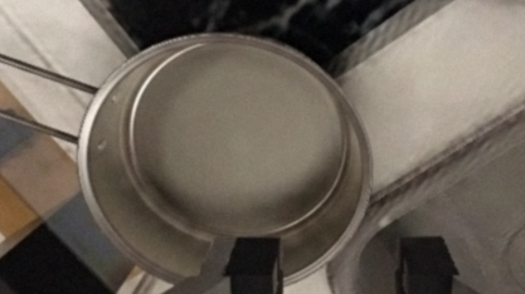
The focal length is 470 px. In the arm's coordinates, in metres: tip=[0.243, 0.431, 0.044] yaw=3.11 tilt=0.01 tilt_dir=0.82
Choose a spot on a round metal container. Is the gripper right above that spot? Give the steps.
Round metal container: at (174, 185)
Going straight down, the gripper lands at: (336, 148)
Offset right in the picture ≈ -0.065 m
Offset up in the picture ≈ -0.015 m
Picture right, in the arm's axes = (cos(yaw), sin(yaw)) = (cos(3.11), sin(3.11)) = (-1.000, 0.032)
Picture up, in the arm's axes = (-sin(yaw), cos(yaw)) = (-0.032, -1.000)
Move = offset right × picture right + offset up × picture up = -0.065 × (-1.000, 0.032) + (-0.015) × (-0.032, -1.000) = (0.065, 0.013) m
Target = tip + move = (0.243, 0.431) + (0.065, 0.013) = (0.308, 0.444) m
Distance to move = √(0.065² + 0.013²) = 0.066 m
Lined up (within 0.02 m)? 0.066 ≥ 0.02, so no
